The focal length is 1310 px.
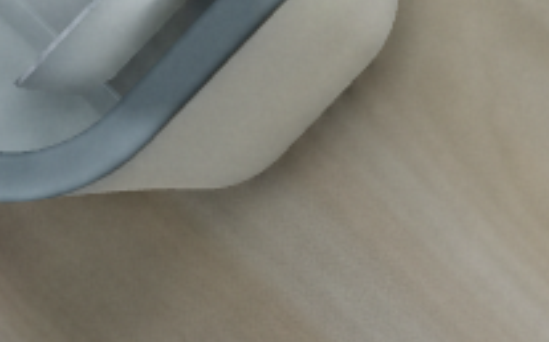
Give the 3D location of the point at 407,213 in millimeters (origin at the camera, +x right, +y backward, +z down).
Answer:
(28, -273, 9)

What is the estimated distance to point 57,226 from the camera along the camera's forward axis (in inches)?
11.24

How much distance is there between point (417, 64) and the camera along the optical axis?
0.27 meters

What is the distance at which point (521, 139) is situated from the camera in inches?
10.58

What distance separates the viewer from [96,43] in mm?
257

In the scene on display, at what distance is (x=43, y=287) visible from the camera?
0.29m

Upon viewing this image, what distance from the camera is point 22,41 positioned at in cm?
27.8

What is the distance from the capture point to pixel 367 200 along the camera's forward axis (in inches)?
10.79

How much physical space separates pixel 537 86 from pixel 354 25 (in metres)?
0.06

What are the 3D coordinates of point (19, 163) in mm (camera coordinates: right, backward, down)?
(-32, -169, -1)

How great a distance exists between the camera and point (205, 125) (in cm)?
19.0

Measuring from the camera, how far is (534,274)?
0.27 metres

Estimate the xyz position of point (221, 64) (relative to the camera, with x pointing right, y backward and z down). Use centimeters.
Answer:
(-0.7, -16.6, -1.3)
